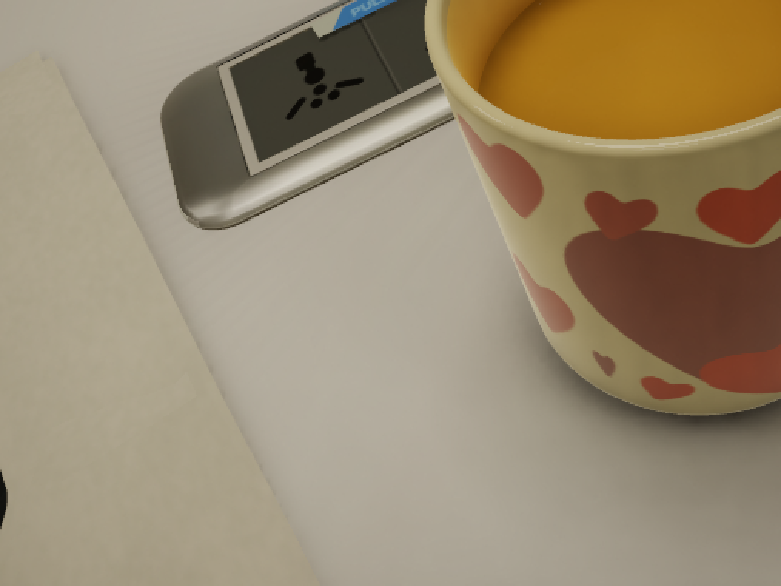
* **sideways and up-down gripper shift to the point at x=524, y=193:** right: 2 cm and up: 1 cm
* **sideways move to the table power strip at x=222, y=136:** left: 6 cm
* **L/R offset from the jaws to the cream rectangular sheet at x=113, y=431:** left: 8 cm
* **jaw tips to the table power strip at x=222, y=136 forward along the gripper's axis:** 20 cm
* **fingertips to the point at x=518, y=50:** right: 2 cm, up: 2 cm and forward: 10 cm
* **the point at x=524, y=193 depth along approach from the fingertips:** 6 cm
